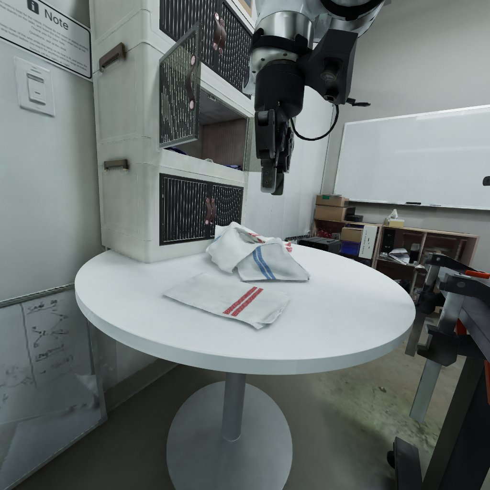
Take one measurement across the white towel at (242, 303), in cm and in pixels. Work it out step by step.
True size: about 22.3 cm
Edge pixels: (174, 286), (281, 313)
Size in the image = sqrt((281 - 174)^2 + (313 - 286)^2) = 110 px
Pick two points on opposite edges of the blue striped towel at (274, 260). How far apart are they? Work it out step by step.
True size: about 10.6 cm
Edge pixels: (274, 238), (274, 279)
Size in the image = 279 - 238 = 41 px
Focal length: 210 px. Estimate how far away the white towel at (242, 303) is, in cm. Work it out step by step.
Distance = focal length * true size / size in the image = 210 * 22.3 / 110 = 42.6 cm
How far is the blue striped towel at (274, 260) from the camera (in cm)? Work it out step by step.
Distance = focal length * true size / size in the image = 210 * 10.6 / 41 = 54.3 cm
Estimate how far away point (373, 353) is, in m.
0.320
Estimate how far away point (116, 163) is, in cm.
60.9
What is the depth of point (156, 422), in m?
0.885
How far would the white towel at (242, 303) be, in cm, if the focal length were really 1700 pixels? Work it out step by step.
Distance = focal length * true size / size in the image = 1700 * 22.3 / 110 = 344.6 cm
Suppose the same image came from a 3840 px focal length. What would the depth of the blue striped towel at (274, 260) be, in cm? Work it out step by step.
Distance = focal length * true size / size in the image = 3840 * 10.6 / 41 = 992.8 cm
